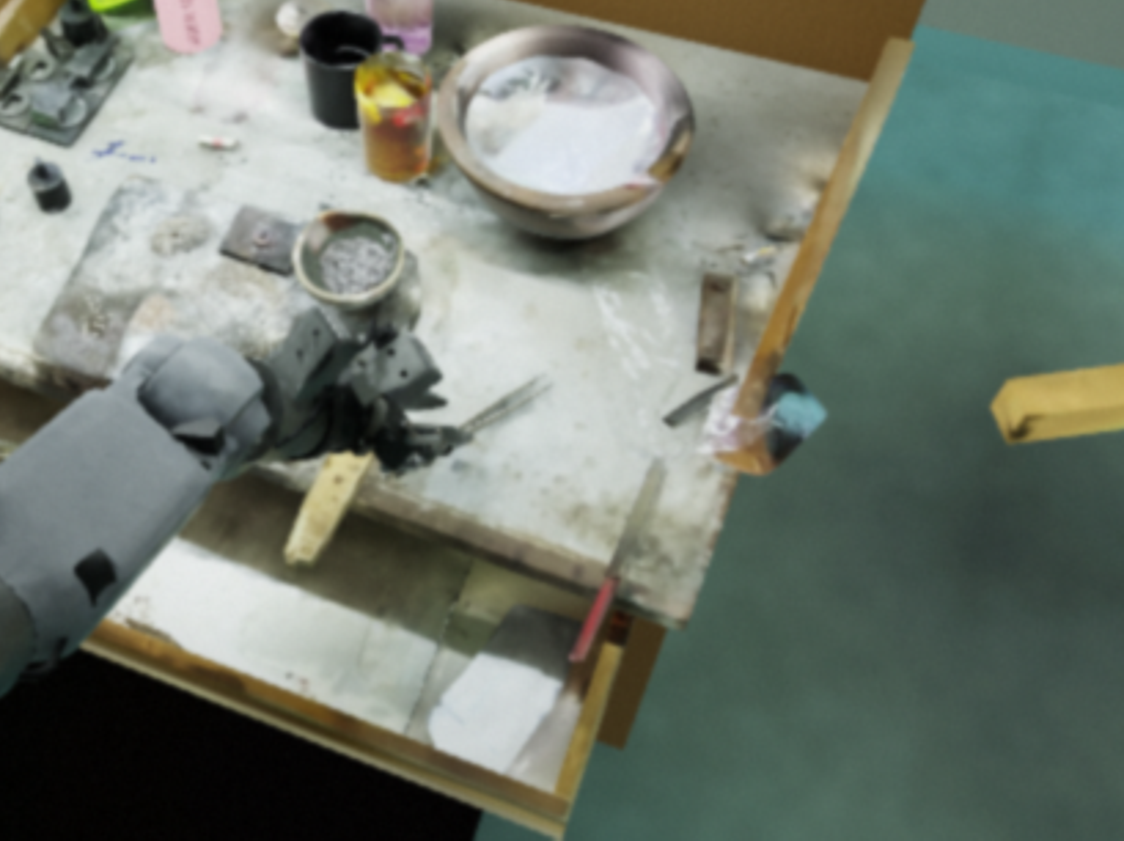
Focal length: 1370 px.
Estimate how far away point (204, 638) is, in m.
1.21
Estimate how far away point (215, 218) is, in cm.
127.0
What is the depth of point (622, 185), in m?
1.18
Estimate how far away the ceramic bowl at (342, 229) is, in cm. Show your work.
Actual span: about 9.7 cm
Opposite edges: (291, 259), (403, 259)
Apparent span = 403 - 291 = 112 px
Depth = focal length * actual span / apparent span = 1370 * 9.7 / 112 = 118.7 cm
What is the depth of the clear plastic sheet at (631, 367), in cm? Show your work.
Actual span: about 7.7 cm
Opposite edges: (593, 373), (681, 361)
Apparent span = sqrt((681 - 593)^2 + (373 - 361)^2) = 89 px
Depth = focal length * actual span / apparent span = 1370 * 7.7 / 89 = 118.5 cm
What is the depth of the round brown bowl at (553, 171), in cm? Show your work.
Actual span: about 22.3 cm
Opposite edges: (484, 42), (648, 207)
Apparent span = sqrt((648 - 484)^2 + (207 - 42)^2) = 233 px
Depth = focal length * actual span / apparent span = 1370 * 22.3 / 233 = 131.1 cm
